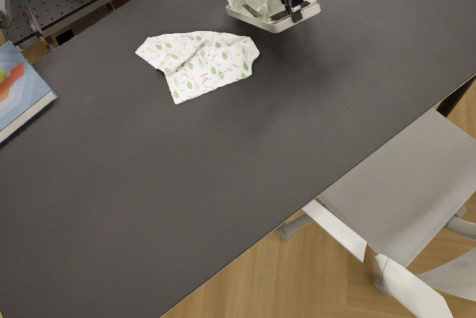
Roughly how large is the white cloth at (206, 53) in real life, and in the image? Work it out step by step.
Real size: about 22.8 cm
Opposite edges: (162, 71), (250, 37)
Apparent size = sqrt((250 - 162)^2 + (71 - 37)^2) = 94 px
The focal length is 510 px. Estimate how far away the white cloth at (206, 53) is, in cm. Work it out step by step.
Depth = focal length * real size / apparent size = 510 * 22.8 / 94 = 123.7 cm
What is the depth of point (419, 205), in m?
1.316
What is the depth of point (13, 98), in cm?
121.7
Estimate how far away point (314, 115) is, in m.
1.140
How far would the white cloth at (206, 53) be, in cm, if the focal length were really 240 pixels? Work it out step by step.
Depth = focal length * real size / apparent size = 240 * 22.8 / 94 = 58.2 cm
